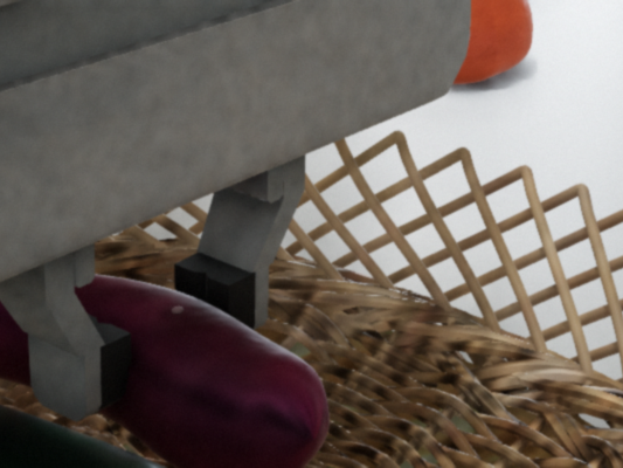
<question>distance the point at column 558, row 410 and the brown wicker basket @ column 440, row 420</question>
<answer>roughly 2.9 cm</answer>
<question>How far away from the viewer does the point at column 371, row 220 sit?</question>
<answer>roughly 52.9 cm</answer>
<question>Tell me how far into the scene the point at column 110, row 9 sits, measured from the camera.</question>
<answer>roughly 30.4 cm</answer>
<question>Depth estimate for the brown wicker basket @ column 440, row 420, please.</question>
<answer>roughly 38.0 cm</answer>
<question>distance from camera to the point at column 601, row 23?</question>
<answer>roughly 74.4 cm</answer>
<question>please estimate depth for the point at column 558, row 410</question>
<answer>roughly 37.0 cm</answer>
